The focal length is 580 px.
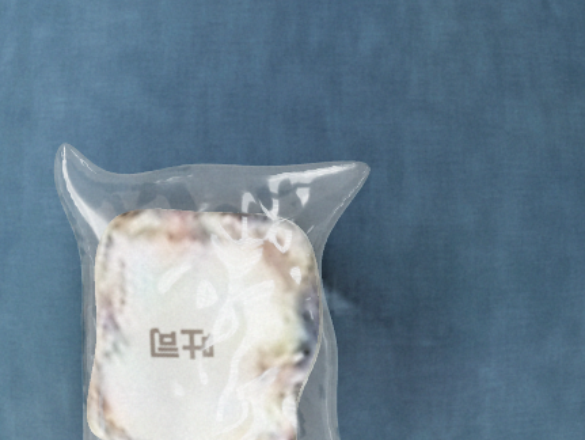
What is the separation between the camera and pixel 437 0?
21.2cm

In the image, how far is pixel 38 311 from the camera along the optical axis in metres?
0.211

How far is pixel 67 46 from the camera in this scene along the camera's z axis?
0.212 metres

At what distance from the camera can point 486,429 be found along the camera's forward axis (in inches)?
8.28

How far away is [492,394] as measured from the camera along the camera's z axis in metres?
0.210

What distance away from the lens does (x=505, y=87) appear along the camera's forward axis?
8.34 inches

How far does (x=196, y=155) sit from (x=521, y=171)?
0.125 metres

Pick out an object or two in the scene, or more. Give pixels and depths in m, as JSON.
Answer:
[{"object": "clear bag", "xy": [197, 321], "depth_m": 0.187}]

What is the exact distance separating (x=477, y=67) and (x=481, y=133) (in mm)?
27

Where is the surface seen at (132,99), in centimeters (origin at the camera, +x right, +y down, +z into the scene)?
(-6.2, -4.5, 21.2)

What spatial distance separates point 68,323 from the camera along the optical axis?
0.693 feet

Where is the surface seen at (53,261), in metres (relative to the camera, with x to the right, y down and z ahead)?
(-0.093, 0.018, 0.211)

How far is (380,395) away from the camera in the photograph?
21.1 cm

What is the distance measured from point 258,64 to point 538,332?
0.151m
